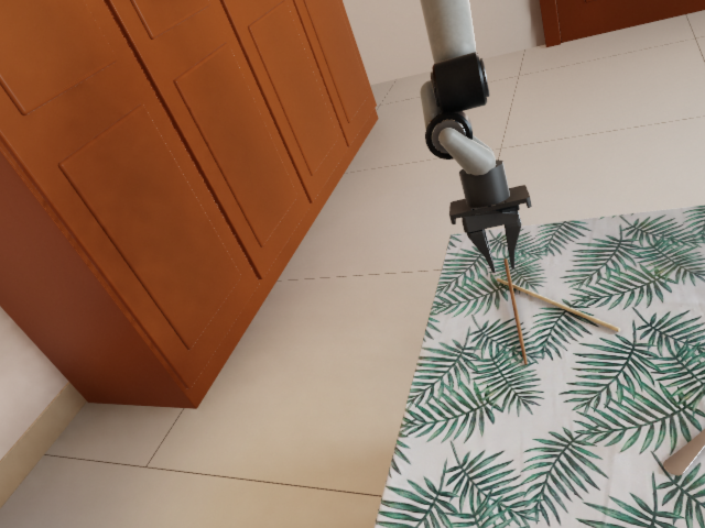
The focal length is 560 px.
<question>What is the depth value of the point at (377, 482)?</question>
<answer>4.2 feet</answer>
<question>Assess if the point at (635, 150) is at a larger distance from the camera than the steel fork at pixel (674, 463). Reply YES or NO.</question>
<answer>YES</answer>
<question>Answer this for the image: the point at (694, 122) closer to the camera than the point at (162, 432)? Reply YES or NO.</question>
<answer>NO</answer>
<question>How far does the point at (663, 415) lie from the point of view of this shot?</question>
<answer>2.0 feet</answer>
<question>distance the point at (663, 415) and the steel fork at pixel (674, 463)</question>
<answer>0.2 feet</answer>
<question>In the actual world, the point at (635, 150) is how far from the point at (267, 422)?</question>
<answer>5.2 feet</answer>
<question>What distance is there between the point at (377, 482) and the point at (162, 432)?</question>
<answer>2.4 feet</answer>
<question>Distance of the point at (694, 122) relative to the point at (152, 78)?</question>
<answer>6.1 feet</answer>
